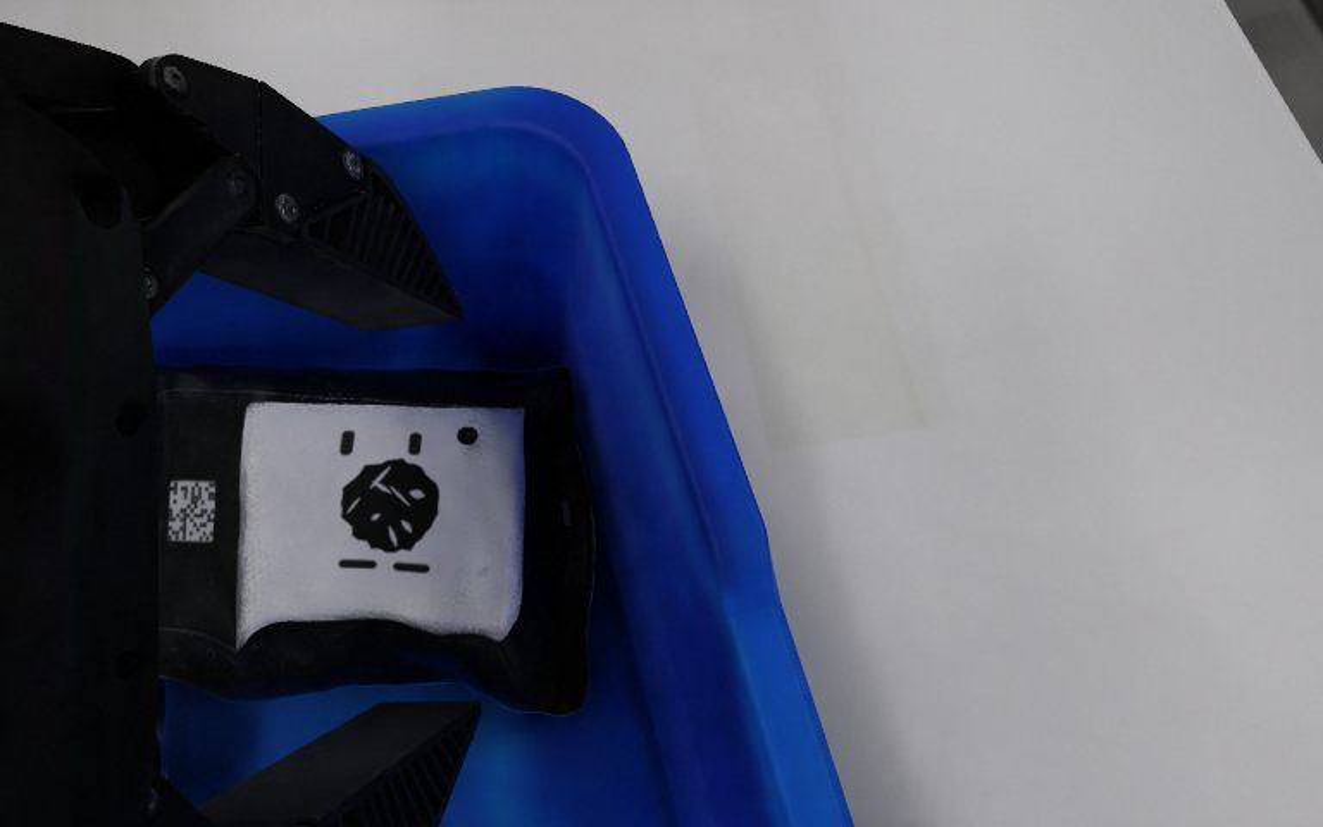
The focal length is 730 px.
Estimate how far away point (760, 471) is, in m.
0.218
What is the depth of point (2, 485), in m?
0.061
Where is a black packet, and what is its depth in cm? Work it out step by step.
Position in the image: (286, 503)
Opposite edges: (374, 687), (375, 368)
Size in the image = sqrt((375 - 374)^2 + (687 - 368)^2) = 319 px
Physical size ≈ 8.0 cm
Depth = focal length * physical size / size in the image = 730 * 8.0 / 319 = 18.3 cm
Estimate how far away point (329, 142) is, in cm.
13.2
